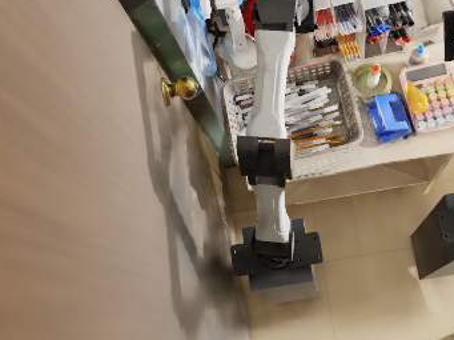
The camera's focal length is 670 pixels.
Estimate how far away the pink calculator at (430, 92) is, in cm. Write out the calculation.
Real size: about 16.1 cm
Edge pixels: (422, 64), (442, 130)
Size in the image = sqrt((442 - 422)^2 + (130 - 64)^2) = 69 px
Distance = focal length * real size / size in the image = 670 * 16.1 / 69 = 156.3 cm
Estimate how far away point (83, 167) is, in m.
0.790
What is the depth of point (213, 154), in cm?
202.1
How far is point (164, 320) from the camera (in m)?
1.053
